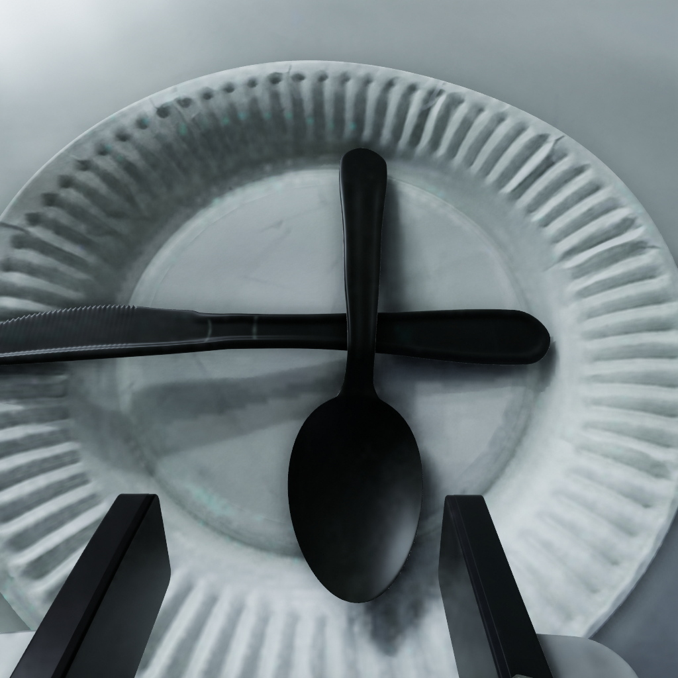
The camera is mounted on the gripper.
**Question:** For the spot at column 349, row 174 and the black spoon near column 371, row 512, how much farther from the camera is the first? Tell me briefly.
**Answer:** The spot at column 349, row 174 sits 4.6 centimeters further back.

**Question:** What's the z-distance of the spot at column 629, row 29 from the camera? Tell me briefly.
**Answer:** The camera is 24.1 centimeters from the spot at column 629, row 29.

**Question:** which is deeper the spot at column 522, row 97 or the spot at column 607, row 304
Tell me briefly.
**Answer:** The spot at column 522, row 97, it's more distant.

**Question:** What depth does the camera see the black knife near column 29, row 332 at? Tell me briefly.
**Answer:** The black knife near column 29, row 332 sits about 16.1 centimeters away.

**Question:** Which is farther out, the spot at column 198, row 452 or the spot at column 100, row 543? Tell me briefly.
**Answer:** That would be the spot at column 198, row 452.

